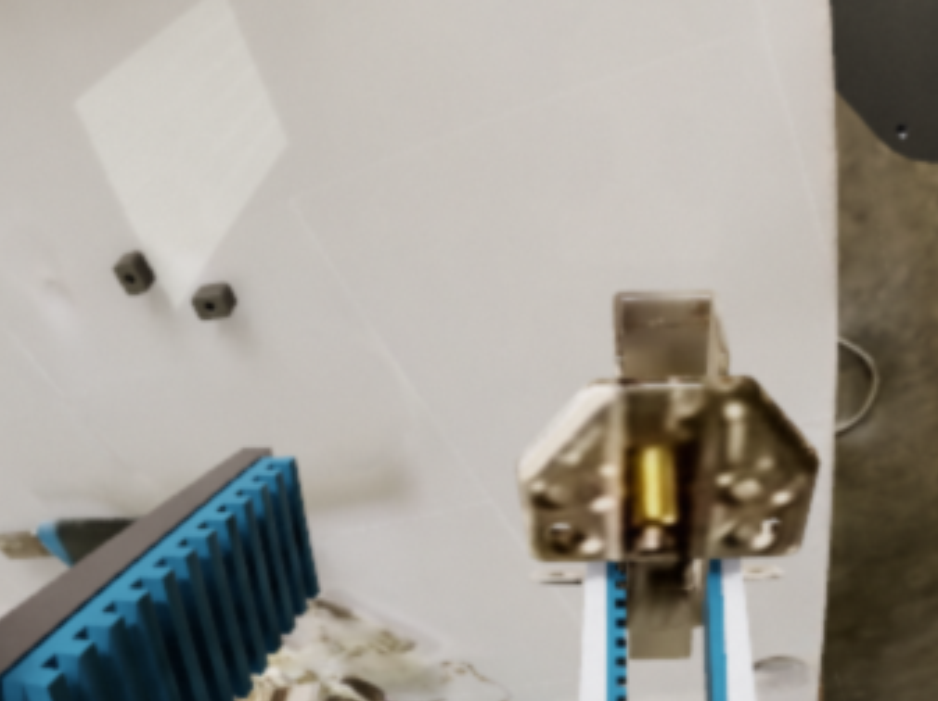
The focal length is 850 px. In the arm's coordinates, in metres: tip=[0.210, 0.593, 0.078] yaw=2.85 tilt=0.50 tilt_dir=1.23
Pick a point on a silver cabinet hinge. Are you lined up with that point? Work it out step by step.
Silver cabinet hinge: pixel (686, 471)
Spot straight below the gripper: (622, 36)
Offset right in the picture ≈ 0.007 m
Offset up in the picture ≈ -0.041 m
Picture right, in the arm's axes = (cos(yaw), sin(yaw)) = (cos(2.85), sin(2.85)) = (-0.958, 0.287)
Picture up, in the arm's axes = (-sin(yaw), cos(yaw)) = (-0.287, -0.958)
Move = offset right * picture right + offset up * picture up = 0.007 * (-0.958, 0.287) + (-0.041) * (-0.287, -0.958) = (0.005, 0.041) m
Goal = tip + move = (0.210, 0.593) + (0.005, 0.041) = (0.215, 0.634) m
Length of the move = sqrt(0.005^2 + 0.041^2) = 0.041 m
Lined up (within 0.02 m)? 0.041 >= 0.02, so no
